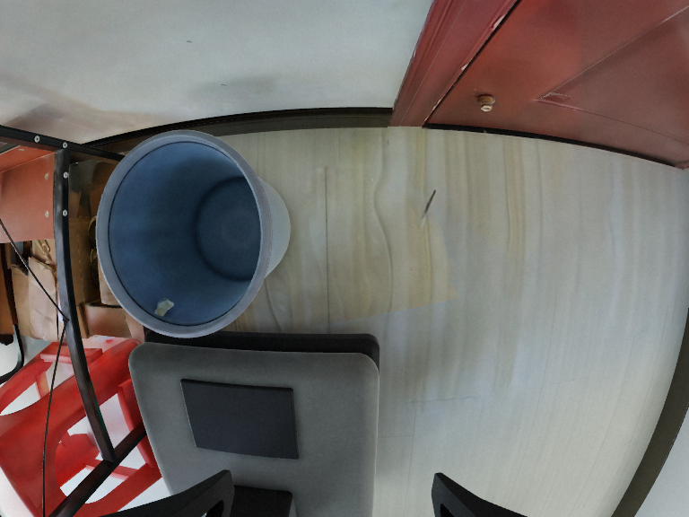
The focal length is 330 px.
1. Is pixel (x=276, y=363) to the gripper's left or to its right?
Left, as far as I can tell.
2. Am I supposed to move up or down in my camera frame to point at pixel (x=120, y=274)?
Up, in the image.
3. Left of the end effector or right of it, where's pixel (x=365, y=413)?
Right, as far as I can tell.
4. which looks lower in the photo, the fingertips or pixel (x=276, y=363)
The fingertips are lower in the photo.
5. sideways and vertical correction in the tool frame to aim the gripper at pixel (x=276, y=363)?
It's 10.3 cm to the left and 9.9 cm down.
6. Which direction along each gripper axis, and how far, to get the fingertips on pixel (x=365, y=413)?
The hand-frame displacement from the fingertips to pixel (x=365, y=413) is 4.0 cm to the right, 18.1 cm down and 35.9 cm forward.
